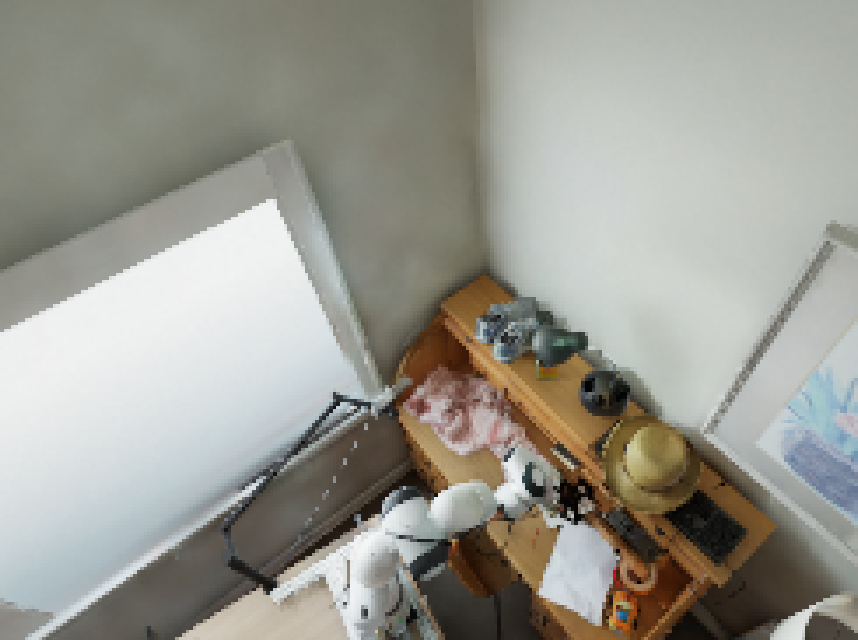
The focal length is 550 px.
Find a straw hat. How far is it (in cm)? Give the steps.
Position in the image: (670, 473)
Endpoints: (631, 506), (671, 426)
Span in the image = sqrt((671 - 631)**2 + (506 - 426)**2) = 89 px
Real span ~ 25.8 cm
Depth = focal length * real span / span in the image = 550 * 25.8 / 89 = 159.4 cm
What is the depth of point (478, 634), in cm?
240.9
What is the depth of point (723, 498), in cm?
157.9
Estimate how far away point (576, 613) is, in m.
1.80
